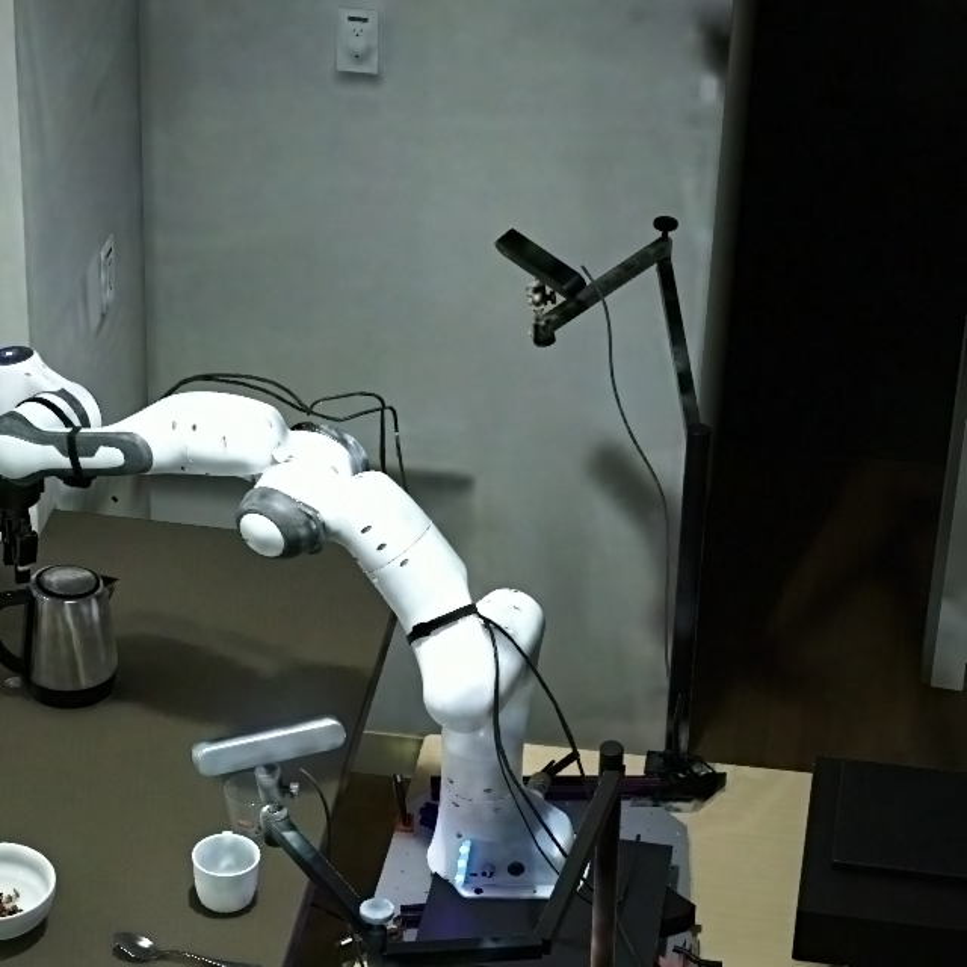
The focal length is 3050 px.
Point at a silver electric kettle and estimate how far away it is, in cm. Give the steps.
Pixel: (59, 594)
Edges: (59, 565), (59, 708)
Size in the image = 708 − 565 = 143 px
Actual size ≈ 20.9 cm
Depth = focal length × actual size / size in the image = 3050 × 20.9 / 143 = 445.8 cm
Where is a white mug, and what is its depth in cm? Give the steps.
Pixel: (230, 852)
Edges: (225, 831), (225, 912)
Size in the image = 912 − 831 = 81 px
Actual size ≈ 11.0 cm
Depth = focal length × actual size / size in the image = 3050 × 11.0 / 81 = 414.2 cm
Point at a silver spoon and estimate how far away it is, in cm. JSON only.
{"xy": [126, 942], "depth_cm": 398.5}
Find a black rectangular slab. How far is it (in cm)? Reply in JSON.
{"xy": [878, 806], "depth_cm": 423.9}
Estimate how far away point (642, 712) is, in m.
5.742
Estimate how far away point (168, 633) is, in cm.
462.8
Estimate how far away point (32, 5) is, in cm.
448.7
